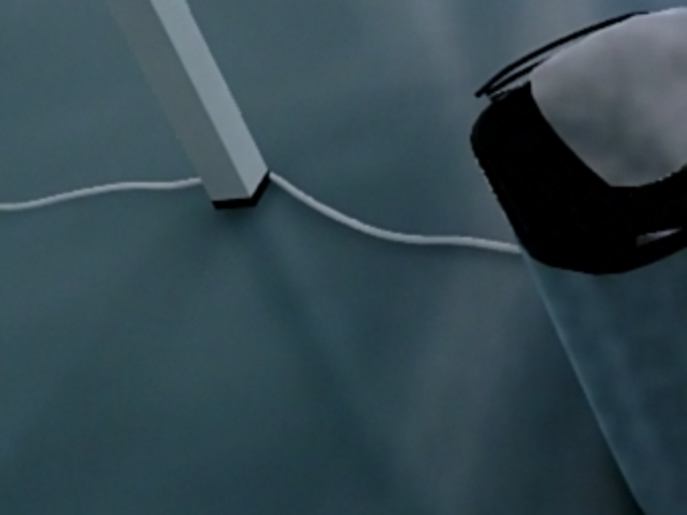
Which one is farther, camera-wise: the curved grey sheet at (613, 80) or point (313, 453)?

Point (313, 453)

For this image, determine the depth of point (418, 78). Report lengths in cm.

Approximately 132.9 centimeters

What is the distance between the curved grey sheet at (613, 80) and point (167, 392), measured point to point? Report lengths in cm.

Approximately 54.4 centimeters

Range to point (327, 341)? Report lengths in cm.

Approximately 100.7 centimeters

